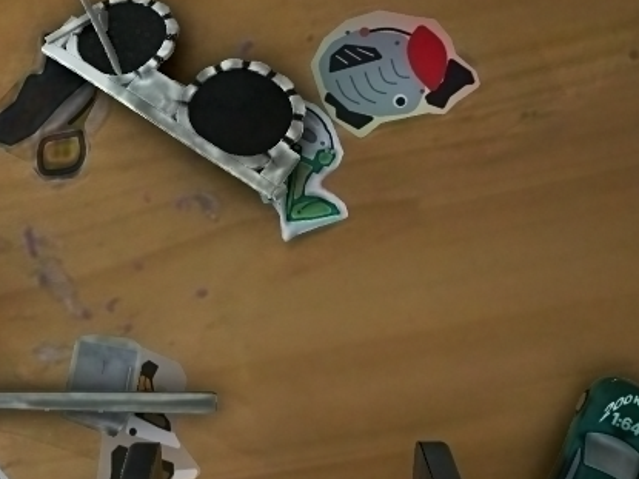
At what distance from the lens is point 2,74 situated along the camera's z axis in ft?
1.065

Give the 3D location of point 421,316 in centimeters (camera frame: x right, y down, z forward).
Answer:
(3.8, 2.9, 29.2)

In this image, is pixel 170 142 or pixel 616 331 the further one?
pixel 170 142

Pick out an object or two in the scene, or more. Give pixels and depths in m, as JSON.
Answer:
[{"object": "green toy car", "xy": [628, 441], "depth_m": 0.265}]

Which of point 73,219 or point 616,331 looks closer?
point 616,331

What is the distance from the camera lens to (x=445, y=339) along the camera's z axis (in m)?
0.290

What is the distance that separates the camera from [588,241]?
0.292m

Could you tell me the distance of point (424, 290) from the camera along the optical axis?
0.294 meters

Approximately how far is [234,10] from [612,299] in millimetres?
187

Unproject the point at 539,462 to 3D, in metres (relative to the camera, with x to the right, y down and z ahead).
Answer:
(0.078, 0.080, 0.280)

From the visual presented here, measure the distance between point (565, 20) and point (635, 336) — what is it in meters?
0.123

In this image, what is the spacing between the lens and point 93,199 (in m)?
0.311

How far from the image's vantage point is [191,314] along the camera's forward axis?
0.299 metres

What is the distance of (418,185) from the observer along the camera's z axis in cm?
30.1

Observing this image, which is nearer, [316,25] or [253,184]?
[253,184]

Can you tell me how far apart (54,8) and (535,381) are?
24.9 centimetres

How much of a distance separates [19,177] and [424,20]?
0.586 ft

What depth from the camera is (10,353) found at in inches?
11.91
